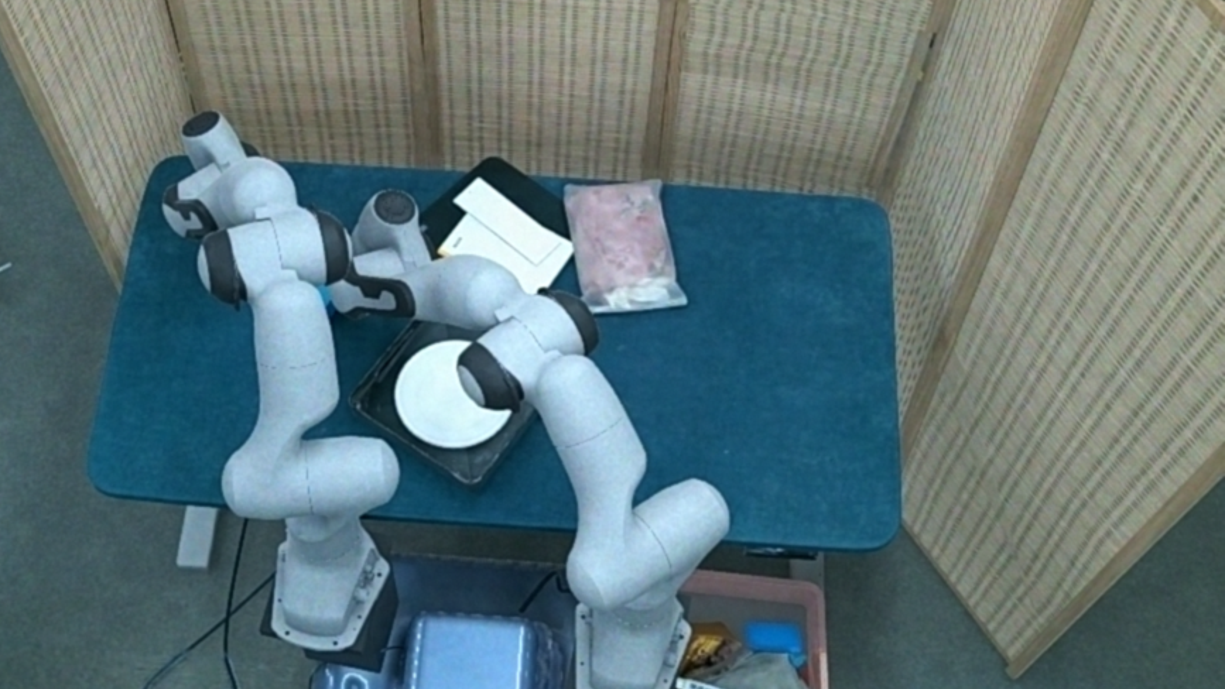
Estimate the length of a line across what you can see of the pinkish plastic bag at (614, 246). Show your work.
Physical size ~ 17.9 cm
Opposite edges: (573, 254), (668, 237)
Size in the image = sqrt((668 - 573)**2 + (254 - 237)**2) = 97 px
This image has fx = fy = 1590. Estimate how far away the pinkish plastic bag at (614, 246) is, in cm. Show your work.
Distance from the camera = focal length * physical size / size in the image = 1590 * 17.9 / 97 = 293.4 cm
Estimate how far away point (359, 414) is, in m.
2.73
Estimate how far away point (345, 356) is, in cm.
283.0
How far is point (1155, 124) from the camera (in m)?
2.10
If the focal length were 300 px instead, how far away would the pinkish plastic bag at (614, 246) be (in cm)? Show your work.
Distance from the camera = focal length * physical size / size in the image = 300 * 17.9 / 97 = 55.4 cm
